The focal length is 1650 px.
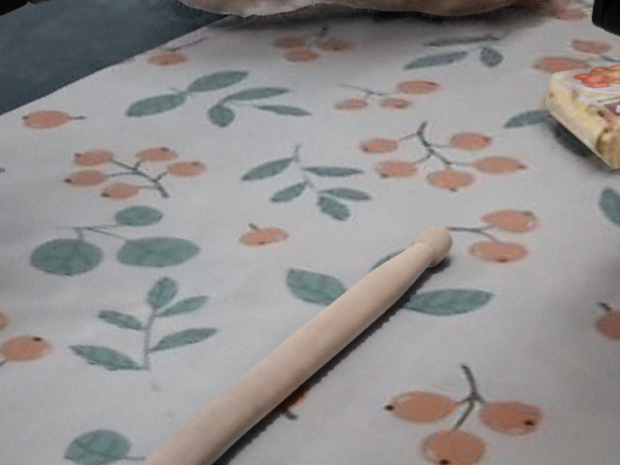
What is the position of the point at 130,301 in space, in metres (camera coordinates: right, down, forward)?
(-0.072, 0.028, 0.663)

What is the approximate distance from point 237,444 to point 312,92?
13.30 inches

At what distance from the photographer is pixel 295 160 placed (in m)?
0.785

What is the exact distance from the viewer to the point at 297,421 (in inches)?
22.62

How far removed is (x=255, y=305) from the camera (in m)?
0.654

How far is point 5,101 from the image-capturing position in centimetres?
88.1

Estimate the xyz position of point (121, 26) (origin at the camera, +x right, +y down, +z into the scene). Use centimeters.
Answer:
(-11.2, -12.3, 98.7)

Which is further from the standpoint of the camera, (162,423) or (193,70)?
(193,70)

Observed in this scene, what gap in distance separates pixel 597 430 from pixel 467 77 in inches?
13.79

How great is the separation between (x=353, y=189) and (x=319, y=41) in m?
0.211

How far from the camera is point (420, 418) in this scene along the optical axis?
57.2 centimetres

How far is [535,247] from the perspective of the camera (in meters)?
0.687

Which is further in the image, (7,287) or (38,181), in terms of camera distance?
(38,181)

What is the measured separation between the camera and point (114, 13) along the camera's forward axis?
1012 mm

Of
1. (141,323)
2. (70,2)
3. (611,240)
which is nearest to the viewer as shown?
(141,323)

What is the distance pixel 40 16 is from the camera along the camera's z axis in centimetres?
101.3

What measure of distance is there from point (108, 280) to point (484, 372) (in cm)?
17.1

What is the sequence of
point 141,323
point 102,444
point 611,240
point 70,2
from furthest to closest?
point 70,2
point 611,240
point 141,323
point 102,444

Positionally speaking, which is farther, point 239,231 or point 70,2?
point 70,2

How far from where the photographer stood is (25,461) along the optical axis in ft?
1.840

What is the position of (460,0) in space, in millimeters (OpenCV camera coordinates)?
(87, -134, 949)

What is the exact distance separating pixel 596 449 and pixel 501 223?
0.179 meters

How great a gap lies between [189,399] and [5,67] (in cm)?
39.3
